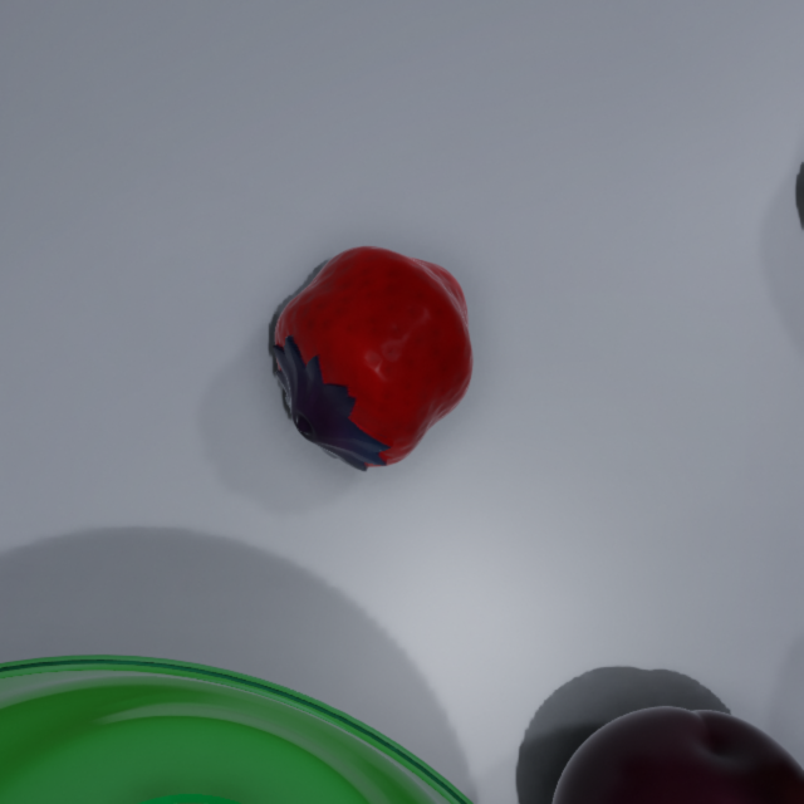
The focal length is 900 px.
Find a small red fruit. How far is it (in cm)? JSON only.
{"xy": [353, 372], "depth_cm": 16.8}
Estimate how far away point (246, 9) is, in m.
0.221
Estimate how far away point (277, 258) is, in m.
0.215
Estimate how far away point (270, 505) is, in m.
0.209
